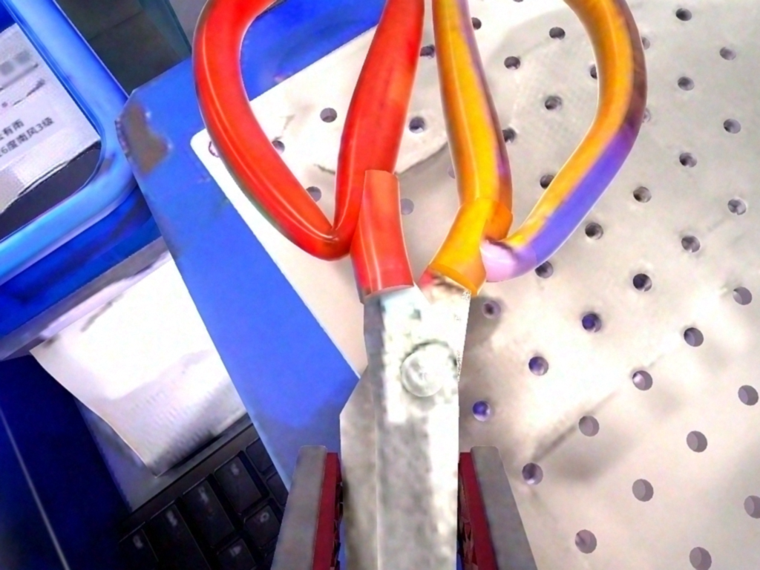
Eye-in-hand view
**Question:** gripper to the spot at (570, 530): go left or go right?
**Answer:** right

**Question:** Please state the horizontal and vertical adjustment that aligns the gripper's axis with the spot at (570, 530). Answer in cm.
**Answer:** right by 5.4 cm / down by 5.4 cm

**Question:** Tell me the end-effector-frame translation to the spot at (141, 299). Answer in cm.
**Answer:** left by 13.3 cm / down by 4.7 cm / forward by 16.9 cm

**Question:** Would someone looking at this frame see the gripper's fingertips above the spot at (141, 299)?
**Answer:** no

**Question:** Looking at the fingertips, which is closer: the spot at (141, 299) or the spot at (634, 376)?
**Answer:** the spot at (634, 376)

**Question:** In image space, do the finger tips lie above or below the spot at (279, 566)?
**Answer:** above

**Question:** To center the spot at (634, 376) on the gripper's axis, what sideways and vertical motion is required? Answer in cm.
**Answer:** right by 8.2 cm / down by 2.3 cm

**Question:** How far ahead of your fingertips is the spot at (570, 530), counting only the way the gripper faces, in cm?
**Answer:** around 3.1 cm

